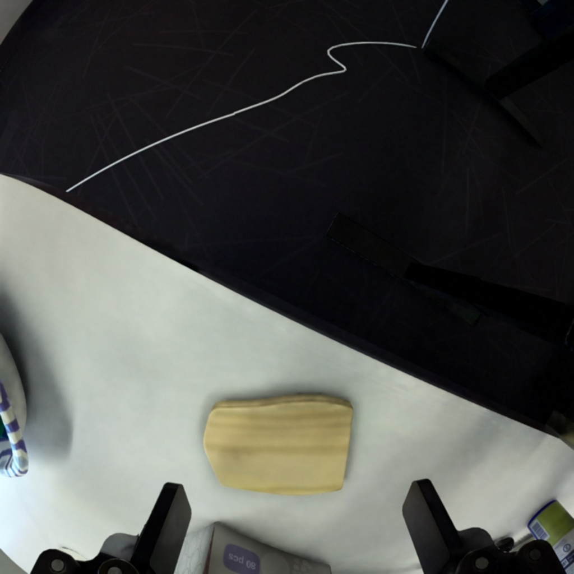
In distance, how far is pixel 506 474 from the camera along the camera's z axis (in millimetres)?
142

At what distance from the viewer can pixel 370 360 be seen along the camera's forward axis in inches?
4.71

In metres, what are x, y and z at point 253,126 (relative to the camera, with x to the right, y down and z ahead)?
(-0.105, -0.497, 0.787)

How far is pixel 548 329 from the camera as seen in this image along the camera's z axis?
26.5 centimetres

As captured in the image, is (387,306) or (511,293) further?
(387,306)

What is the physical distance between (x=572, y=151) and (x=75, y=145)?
2213 millimetres

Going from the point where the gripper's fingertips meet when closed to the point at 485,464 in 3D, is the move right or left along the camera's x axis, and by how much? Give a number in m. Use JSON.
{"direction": "right", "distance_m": 0.134}

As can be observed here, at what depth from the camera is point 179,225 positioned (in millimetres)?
835

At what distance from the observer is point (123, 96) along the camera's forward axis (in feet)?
2.446

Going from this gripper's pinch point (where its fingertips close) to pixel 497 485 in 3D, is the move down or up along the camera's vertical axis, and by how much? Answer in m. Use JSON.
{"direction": "down", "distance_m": 0.079}

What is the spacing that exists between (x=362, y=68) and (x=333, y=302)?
0.818 m

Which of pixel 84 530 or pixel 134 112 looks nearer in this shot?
pixel 84 530

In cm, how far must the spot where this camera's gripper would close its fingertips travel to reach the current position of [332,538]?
11.5

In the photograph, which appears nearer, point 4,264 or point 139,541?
point 139,541

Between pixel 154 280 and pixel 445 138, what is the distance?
1.050 m

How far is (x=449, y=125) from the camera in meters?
0.785

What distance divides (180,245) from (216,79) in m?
0.576

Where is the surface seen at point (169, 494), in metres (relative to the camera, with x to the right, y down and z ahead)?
(-0.041, 0.072, 0.075)

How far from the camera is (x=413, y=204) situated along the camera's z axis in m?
0.836

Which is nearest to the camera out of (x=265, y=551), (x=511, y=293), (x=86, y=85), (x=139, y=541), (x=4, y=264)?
(x=139, y=541)

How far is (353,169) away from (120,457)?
88.5 centimetres

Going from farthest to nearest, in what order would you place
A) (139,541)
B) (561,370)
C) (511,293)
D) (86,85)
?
(561,370)
(86,85)
(511,293)
(139,541)

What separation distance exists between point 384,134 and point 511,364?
1081 mm

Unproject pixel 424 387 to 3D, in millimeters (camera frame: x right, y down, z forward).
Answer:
(67, 49, 123)

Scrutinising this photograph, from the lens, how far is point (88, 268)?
110mm

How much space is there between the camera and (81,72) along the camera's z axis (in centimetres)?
70.8

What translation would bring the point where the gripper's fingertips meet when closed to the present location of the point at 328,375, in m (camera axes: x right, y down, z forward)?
(0.015, -0.040, 0.024)
